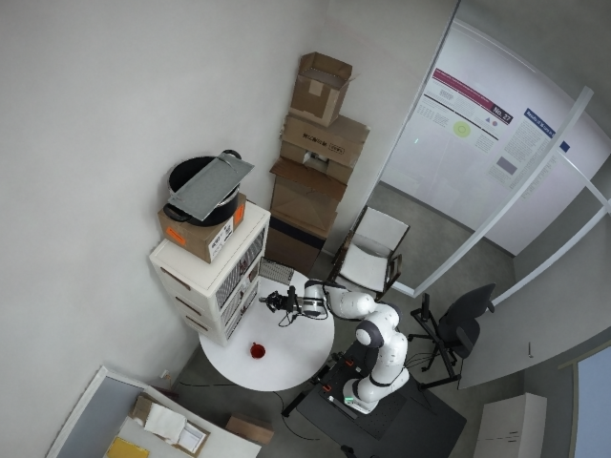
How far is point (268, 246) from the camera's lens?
262.5cm

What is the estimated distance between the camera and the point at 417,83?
141.3 cm

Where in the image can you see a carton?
[310, 89]

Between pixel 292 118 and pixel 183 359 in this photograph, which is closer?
pixel 292 118

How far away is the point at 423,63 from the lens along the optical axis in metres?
1.306

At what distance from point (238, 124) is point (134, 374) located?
1.443m

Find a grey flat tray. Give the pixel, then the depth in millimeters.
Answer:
[205,195], 781 millimeters

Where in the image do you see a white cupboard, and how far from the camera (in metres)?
(218,316), 1.061 metres

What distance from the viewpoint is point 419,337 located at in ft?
7.996

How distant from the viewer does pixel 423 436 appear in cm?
112.2

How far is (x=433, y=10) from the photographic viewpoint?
1.037 metres

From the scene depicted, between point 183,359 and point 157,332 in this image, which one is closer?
point 157,332

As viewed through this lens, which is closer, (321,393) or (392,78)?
(321,393)

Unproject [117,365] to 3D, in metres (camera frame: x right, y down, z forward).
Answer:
(-0.896, 0.655, 0.921)

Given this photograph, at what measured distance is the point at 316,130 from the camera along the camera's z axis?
1.570 metres

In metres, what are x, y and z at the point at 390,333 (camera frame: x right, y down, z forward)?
(0.314, 0.385, 0.887)

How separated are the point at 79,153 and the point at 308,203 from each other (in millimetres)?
1741

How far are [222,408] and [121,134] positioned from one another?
215.0cm

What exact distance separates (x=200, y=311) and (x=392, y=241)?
183.4 centimetres

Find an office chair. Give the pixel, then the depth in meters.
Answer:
(470, 307), 1.845 meters

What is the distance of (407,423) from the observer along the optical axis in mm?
1175
